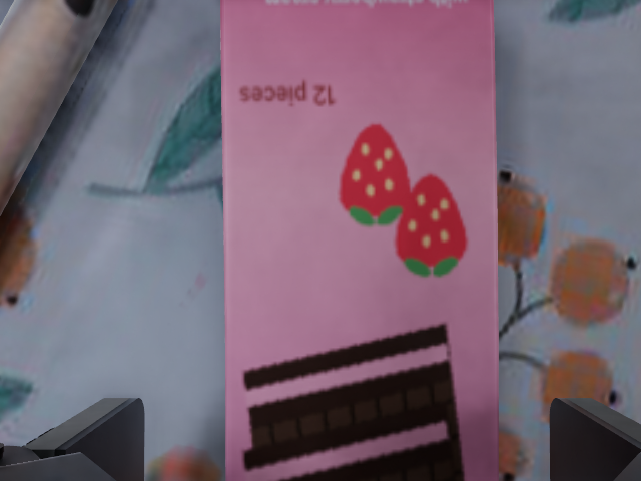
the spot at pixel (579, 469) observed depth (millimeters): 110
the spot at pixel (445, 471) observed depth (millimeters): 115
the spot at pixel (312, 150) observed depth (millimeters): 116
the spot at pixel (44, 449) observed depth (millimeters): 90
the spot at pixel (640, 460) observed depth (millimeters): 65
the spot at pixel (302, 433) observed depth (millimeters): 115
